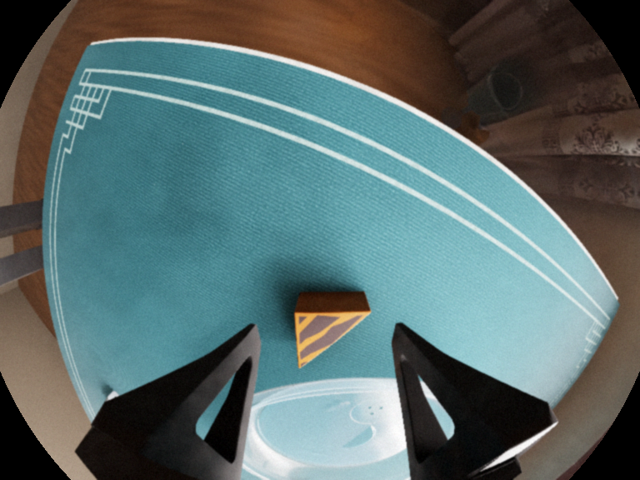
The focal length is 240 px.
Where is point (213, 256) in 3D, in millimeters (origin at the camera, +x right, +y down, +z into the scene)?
(-70, 11, 147)

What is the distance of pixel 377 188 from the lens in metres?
0.14

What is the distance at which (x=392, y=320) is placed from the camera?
0.497 feet

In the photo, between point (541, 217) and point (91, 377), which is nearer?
point (541, 217)

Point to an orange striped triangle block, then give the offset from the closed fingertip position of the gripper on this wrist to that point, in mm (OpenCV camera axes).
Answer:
(332, 313), offset (4, -4, 20)

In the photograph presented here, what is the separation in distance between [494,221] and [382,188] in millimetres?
87

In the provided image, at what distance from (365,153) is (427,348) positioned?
0.350 feet

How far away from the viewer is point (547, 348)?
0.16 meters

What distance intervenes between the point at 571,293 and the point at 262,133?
320mm

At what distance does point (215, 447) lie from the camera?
6.1cm

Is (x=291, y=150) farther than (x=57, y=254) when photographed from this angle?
No

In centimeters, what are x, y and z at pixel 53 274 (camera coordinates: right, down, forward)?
(-34.1, 4.4, 16.4)

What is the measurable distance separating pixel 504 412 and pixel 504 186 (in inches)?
5.99

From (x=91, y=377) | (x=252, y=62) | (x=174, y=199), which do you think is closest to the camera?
(x=252, y=62)

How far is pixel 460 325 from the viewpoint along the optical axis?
0.15 m

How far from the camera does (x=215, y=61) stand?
0.391ft

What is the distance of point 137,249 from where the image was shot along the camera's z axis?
0.15 m

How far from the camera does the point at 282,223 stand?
14.1 centimetres
